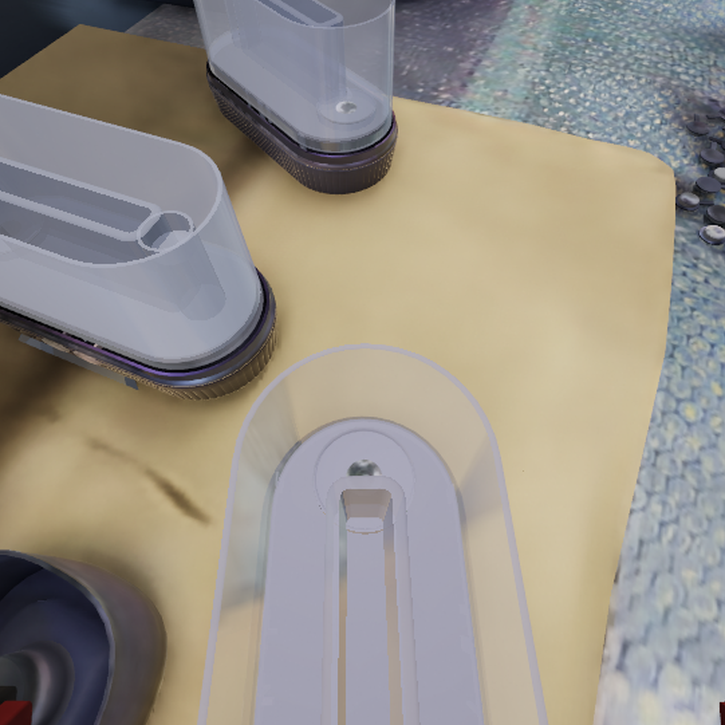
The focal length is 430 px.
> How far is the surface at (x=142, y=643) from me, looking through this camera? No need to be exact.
15 cm.
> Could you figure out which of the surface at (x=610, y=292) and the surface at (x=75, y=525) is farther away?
The surface at (x=610, y=292).
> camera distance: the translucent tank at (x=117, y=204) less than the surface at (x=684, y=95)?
Yes.
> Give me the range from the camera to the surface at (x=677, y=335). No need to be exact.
24 cm.
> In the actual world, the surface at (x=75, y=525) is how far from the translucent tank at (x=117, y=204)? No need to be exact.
14 cm.
